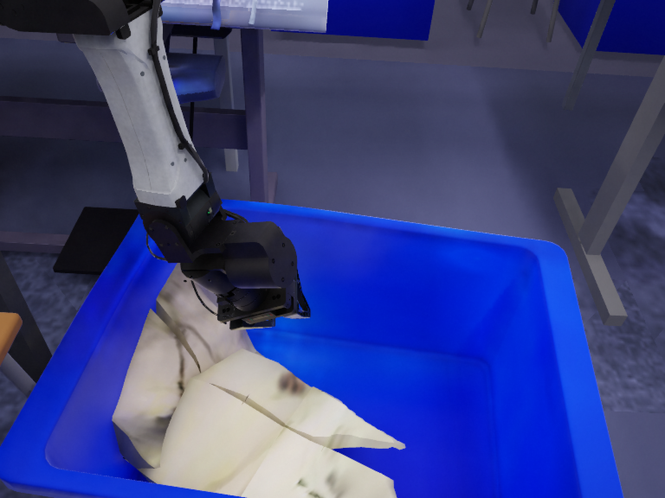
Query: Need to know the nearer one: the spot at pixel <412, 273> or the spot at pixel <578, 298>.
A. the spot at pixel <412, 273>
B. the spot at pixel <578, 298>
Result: A
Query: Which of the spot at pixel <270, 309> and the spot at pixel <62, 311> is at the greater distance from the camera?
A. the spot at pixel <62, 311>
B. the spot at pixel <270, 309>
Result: A
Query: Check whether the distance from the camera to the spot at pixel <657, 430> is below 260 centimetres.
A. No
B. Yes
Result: B
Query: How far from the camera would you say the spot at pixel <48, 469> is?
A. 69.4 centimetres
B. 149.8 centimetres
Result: A
